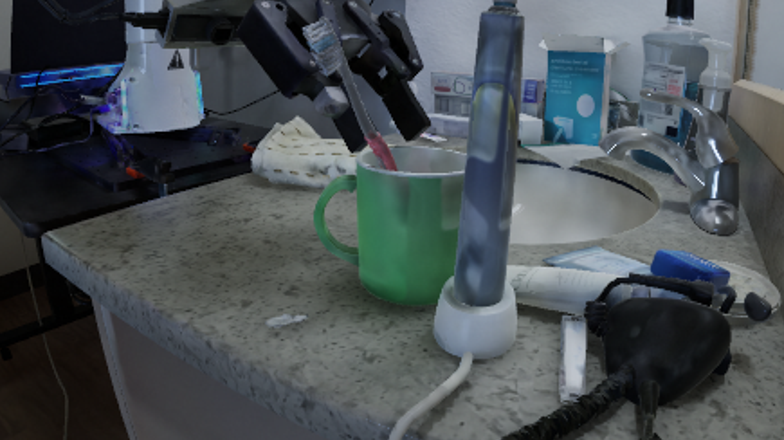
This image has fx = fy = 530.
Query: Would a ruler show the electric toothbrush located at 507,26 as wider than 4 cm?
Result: No
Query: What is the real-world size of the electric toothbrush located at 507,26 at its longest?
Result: 15.2 cm
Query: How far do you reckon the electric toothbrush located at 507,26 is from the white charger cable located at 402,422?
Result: 18.0 cm
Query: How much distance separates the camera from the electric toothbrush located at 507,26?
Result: 24.0 cm
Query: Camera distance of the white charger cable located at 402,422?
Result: 18.9 cm
